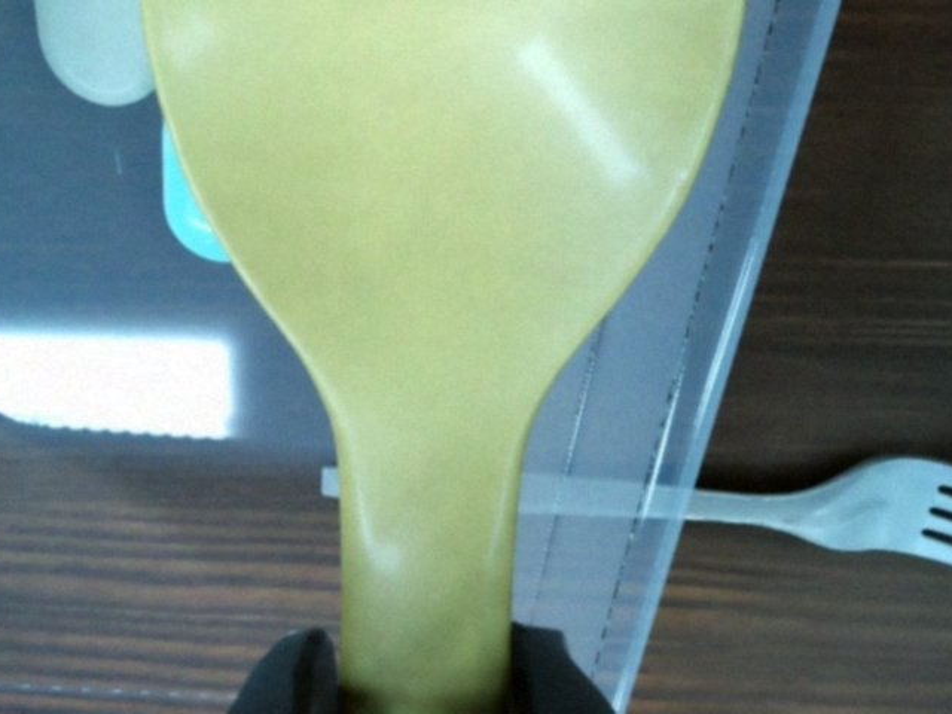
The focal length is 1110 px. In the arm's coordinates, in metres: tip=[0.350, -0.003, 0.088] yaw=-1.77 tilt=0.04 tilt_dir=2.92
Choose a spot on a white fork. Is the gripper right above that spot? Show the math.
White fork: at (863, 502)
Going straight down, the gripper lands at: (404, 145)
Gap right in the image ≈ 0.103 m
Gap up in the image ≈ -0.081 m
Image right, in the arm's axes = (cos(yaw), sin(yaw)) = (cos(-1.77), sin(-1.77)) = (-0.198, -0.980)
Image up, in the arm's axes = (-sin(yaw), cos(yaw)) = (0.980, -0.198)
Move = gap right × image right + gap up × image up = 0.103 × (-0.198, -0.980) + (-0.081) × (0.980, -0.198) = (-0.100, -0.085) m
Goal = tip + move = (0.350, -0.003) + (-0.100, -0.085) = (0.250, -0.088) m
Distance to move = √((-0.100)² + (-0.085)²) = 0.131 m
Lined up (within 0.02 m)? 0.131 ≥ 0.02, so no
